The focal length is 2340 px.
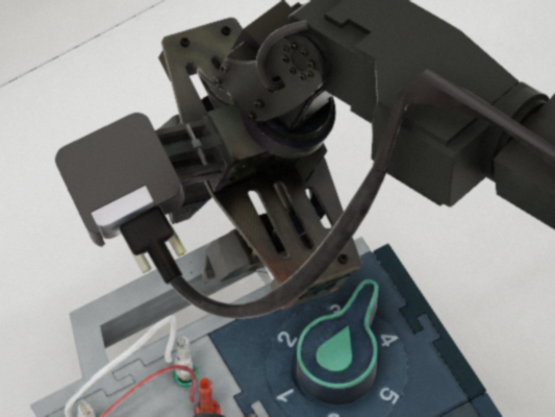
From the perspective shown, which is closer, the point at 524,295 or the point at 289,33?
the point at 289,33

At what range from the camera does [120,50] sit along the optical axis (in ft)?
4.643

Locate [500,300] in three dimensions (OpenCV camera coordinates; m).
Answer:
(0.127, 0.053, 1.334)

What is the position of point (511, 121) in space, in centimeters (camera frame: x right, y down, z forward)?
(9.7, -3.6, 97.0)

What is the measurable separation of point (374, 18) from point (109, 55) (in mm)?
400

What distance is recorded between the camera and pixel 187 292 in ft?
3.543

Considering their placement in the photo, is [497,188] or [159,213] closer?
[497,188]

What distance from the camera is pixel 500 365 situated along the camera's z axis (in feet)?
4.315

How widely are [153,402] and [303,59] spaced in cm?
24.7

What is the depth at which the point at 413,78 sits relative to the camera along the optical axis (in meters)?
1.014

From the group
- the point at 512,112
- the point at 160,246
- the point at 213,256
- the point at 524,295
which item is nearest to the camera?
the point at 512,112

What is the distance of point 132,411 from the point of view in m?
1.211

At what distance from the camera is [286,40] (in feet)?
3.435

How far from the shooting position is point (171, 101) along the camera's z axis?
1.398 m

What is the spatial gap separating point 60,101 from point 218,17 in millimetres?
111

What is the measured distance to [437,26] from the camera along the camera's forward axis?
1.037m

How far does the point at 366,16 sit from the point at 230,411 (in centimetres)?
26.2
